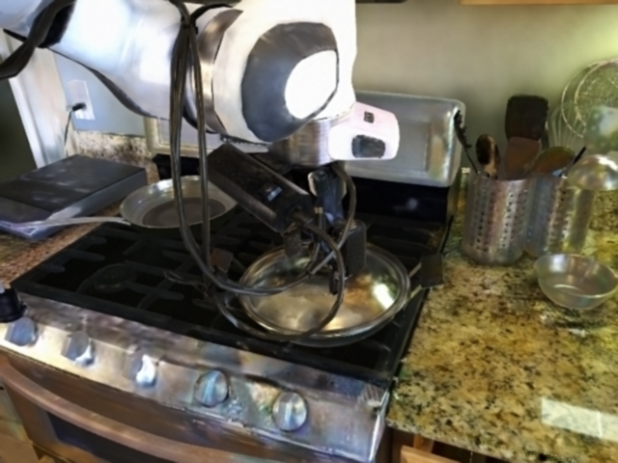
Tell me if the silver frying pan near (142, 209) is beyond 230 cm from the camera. no
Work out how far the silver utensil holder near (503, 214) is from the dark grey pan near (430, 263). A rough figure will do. roughly 26 cm
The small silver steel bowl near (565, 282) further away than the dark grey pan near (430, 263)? yes
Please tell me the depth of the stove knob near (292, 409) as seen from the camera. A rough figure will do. roughly 70 cm
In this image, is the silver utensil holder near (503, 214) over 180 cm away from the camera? no
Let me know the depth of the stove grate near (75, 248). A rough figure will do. roughly 110 cm
